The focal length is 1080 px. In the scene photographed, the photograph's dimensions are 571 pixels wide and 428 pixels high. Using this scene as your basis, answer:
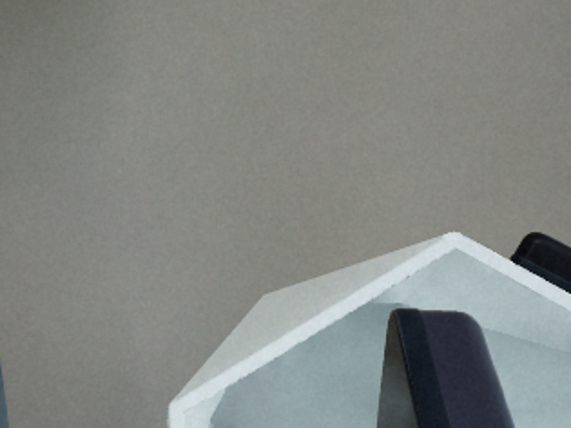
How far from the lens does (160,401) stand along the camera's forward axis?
0.369 m

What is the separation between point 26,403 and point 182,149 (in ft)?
0.319

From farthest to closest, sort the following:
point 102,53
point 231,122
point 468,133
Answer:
point 468,133 > point 231,122 > point 102,53

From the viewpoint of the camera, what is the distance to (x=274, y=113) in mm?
358

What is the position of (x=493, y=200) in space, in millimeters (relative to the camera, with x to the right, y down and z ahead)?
(79, -5, 415)

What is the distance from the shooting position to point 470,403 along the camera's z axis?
6.7cm

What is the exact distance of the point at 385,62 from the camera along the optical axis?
373mm

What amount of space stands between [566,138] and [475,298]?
0.852 feet

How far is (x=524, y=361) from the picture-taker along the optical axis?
0.202 metres

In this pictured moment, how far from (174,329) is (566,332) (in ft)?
0.707

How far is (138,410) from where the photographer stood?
1.201ft

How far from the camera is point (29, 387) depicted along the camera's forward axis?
34.3 cm

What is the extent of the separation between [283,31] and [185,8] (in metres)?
0.036

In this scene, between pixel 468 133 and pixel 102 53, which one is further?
pixel 468 133

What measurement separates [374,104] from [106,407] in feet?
0.455

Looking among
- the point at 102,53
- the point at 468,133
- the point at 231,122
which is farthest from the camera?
the point at 468,133

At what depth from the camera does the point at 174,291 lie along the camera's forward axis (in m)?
0.359

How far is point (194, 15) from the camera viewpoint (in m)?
0.334

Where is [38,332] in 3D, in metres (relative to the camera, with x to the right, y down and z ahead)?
(-0.079, 0.038, 0.339)

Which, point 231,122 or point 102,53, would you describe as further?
point 231,122

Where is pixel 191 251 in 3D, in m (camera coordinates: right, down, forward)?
(-0.031, 0.012, 0.358)

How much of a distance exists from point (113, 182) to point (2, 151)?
37mm
